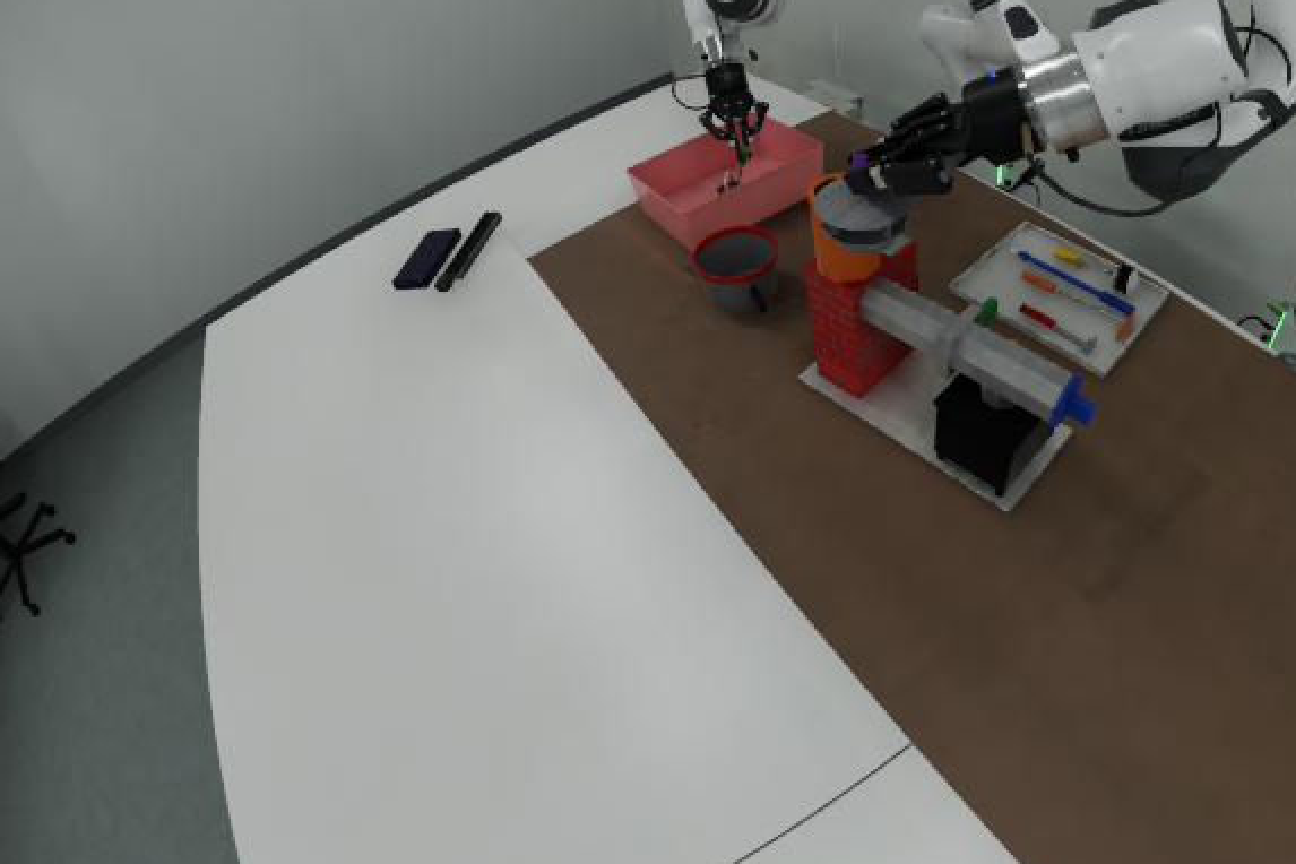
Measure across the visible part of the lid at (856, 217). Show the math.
Real size: about 8.5 cm
Edges: (814, 209), (904, 226)
Size in the image = sqrt((904 - 814)^2 + (226 - 209)^2) = 92 px
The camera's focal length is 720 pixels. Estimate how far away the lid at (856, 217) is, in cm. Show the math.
Distance from the camera = focal length * real size / size in the image = 720 * 8.5 / 92 = 66.5 cm
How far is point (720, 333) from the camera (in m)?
1.15
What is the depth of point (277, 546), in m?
1.00
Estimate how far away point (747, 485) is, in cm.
92.6
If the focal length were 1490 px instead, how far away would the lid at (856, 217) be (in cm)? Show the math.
Distance from the camera = focal length * real size / size in the image = 1490 * 8.5 / 92 = 137.7 cm
